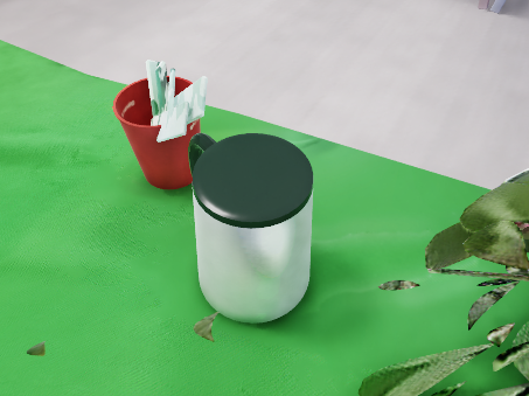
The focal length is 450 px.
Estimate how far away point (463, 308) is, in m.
0.320
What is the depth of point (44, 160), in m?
0.420
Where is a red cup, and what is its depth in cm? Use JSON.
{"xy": [159, 132], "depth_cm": 34.1}
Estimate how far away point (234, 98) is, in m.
1.811
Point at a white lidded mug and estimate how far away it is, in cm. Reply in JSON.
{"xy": [253, 173], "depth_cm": 25.6}
